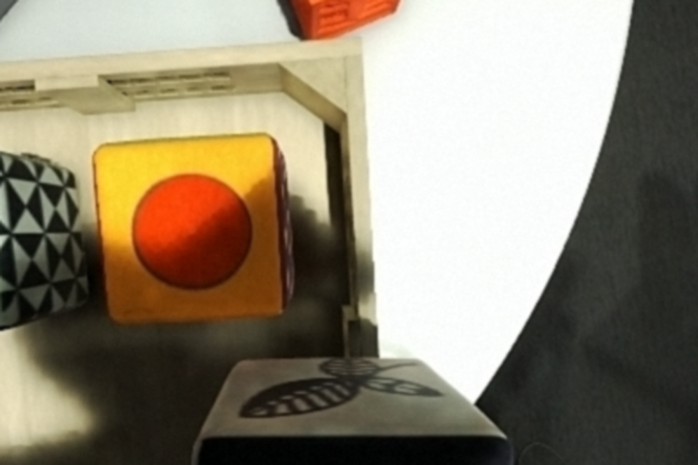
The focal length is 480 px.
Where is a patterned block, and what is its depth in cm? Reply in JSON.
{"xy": [225, 244], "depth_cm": 20.1}
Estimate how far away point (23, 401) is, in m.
0.286
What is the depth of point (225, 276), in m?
0.202
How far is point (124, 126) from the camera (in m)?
0.275
